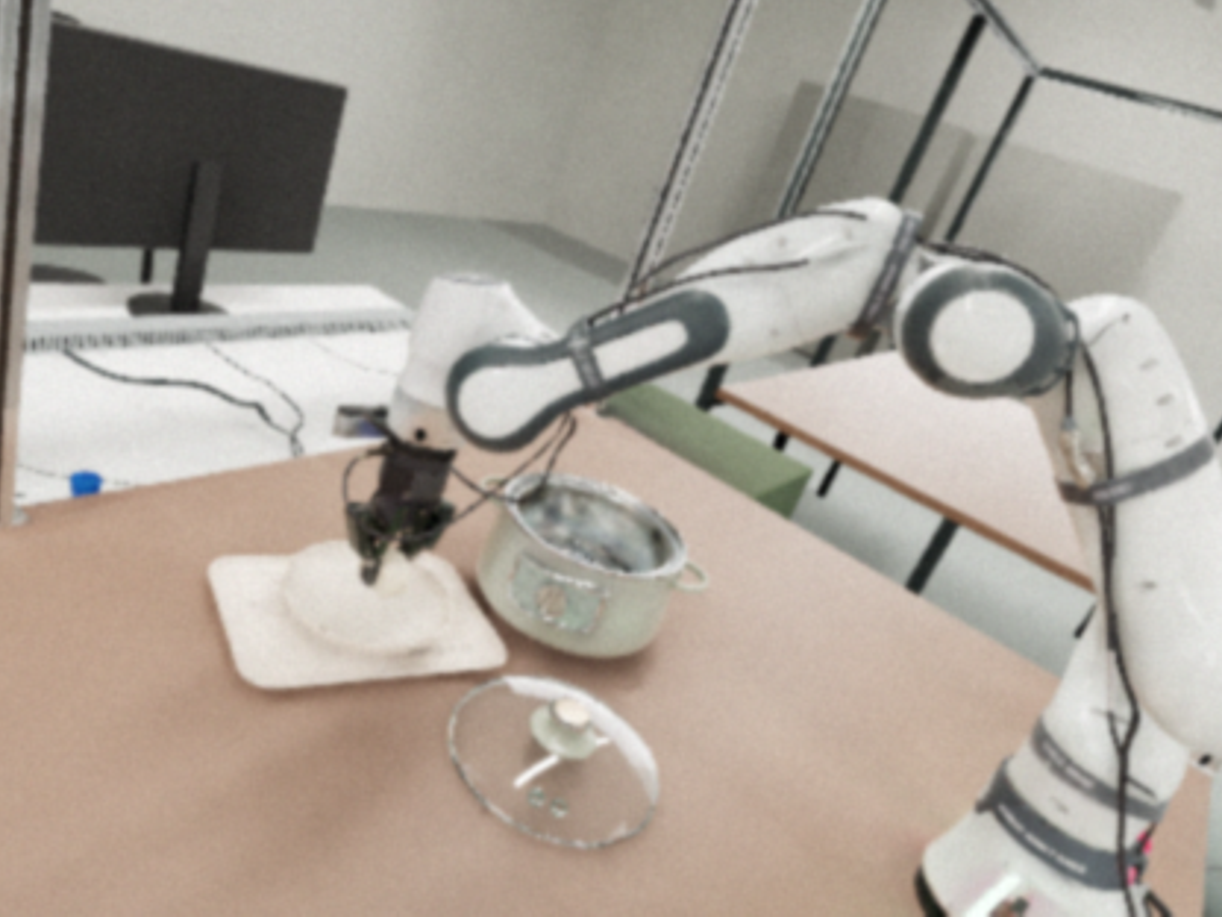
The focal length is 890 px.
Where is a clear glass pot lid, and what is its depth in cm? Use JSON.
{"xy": [527, 742], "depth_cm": 87.7}
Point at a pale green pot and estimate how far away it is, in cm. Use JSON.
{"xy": [580, 601], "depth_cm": 101.7}
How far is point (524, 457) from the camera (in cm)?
157.2
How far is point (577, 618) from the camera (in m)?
1.02
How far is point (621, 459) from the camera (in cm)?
169.9
